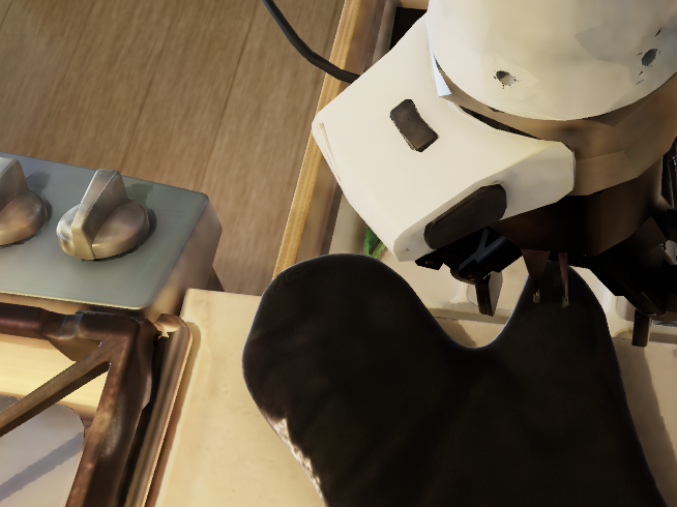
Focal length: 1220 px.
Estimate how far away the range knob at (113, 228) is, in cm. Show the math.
Actual size ≈ 4.0 cm
Edges: (80, 203), (136, 245)
Apparent size = √((136 - 80)² + (245 - 203)²) = 70 px
Distance = focal length × actual size / apparent size = 1220 × 4.0 / 70 = 69.7 cm
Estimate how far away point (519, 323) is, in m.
0.599
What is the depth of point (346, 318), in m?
0.621
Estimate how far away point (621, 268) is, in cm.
50.8
